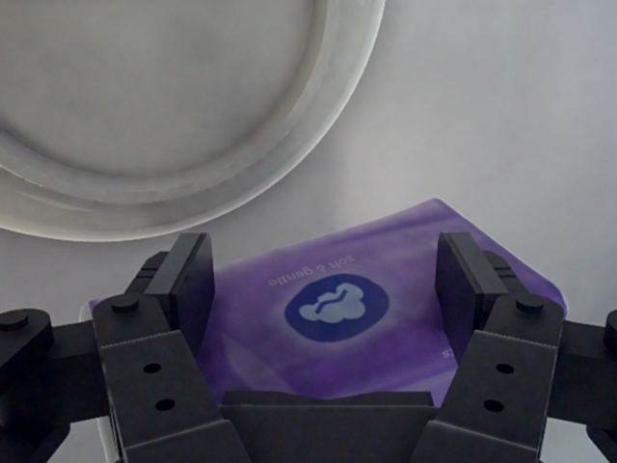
Query: Check if the spot at pixel (x=346, y=432) is closer to camera than the spot at pixel (x=346, y=63).
a: No b: Yes
Result: b
Query: Any idea how far the spot at pixel (x=502, y=423) is from the spot at pixel (x=311, y=97)?
a: 9 cm b: 15 cm
Result: b
Query: Checking: how far is the spot at pixel (x=406, y=225) from my camera right now?
a: 2 cm b: 4 cm c: 9 cm d: 19 cm
Result: d
Query: Camera-to-spot at pixel (x=502, y=423) range?
a: 11 cm b: 17 cm c: 27 cm d: 7 cm
Result: d
Query: Estimate how far from the lens the spot at pixel (x=354, y=403) is.
a: 12 cm b: 17 cm c: 6 cm d: 9 cm
Result: d
